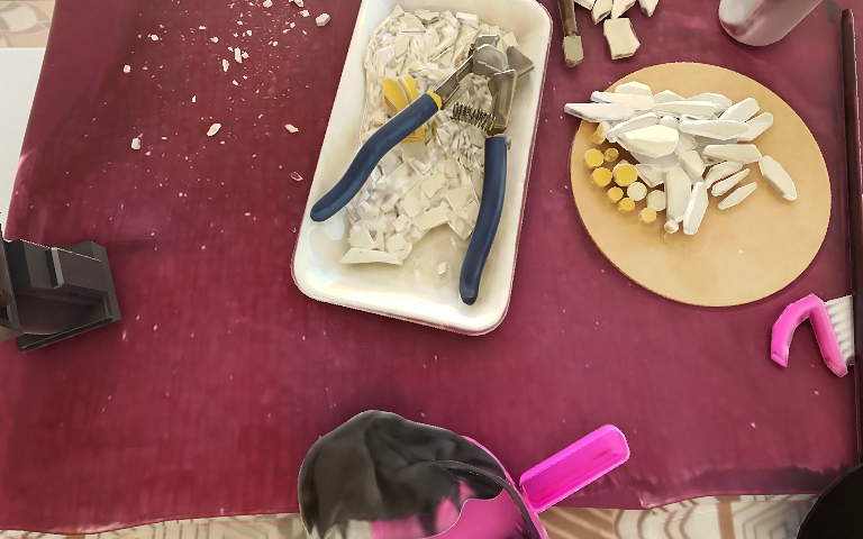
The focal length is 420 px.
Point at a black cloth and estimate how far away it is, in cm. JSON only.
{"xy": [380, 477], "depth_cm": 23.7}
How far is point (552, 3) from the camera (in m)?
0.37
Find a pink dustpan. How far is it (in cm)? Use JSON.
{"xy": [543, 478], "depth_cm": 27.3}
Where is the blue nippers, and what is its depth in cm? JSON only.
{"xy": [488, 62], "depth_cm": 31.6}
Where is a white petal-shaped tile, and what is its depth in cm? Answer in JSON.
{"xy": [696, 127], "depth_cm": 32.3}
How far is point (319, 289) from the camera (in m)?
0.30
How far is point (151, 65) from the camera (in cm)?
35.6
